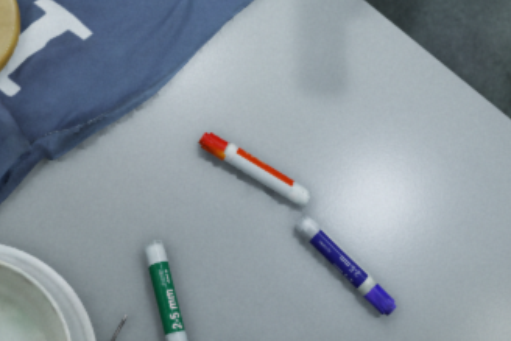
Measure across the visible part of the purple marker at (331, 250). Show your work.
Real span ≈ 9.4 cm
Edge pixels: (300, 219), (370, 290)
Span in the image = √((370 − 300)² + (290 − 219)²) = 100 px
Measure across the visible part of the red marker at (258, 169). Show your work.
Real span ≈ 9.5 cm
Edge pixels: (224, 149), (309, 200)
Span in the image = √((309 − 224)² + (200 − 149)²) = 99 px
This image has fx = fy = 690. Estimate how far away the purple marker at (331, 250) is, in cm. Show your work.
Distance = focal length × real span / span in the image = 690 × 9.4 / 100 = 64.9 cm
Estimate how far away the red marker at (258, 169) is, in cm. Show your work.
Distance = focal length × real span / span in the image = 690 × 9.5 / 99 = 66.2 cm
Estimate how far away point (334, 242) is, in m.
0.657
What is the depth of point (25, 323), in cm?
58.1
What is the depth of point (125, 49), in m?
0.696
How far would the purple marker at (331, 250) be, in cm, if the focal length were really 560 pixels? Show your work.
Distance = focal length × real span / span in the image = 560 × 9.4 / 100 = 52.6 cm
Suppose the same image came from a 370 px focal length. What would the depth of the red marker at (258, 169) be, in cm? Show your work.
Distance = focal length × real span / span in the image = 370 × 9.5 / 99 = 35.5 cm
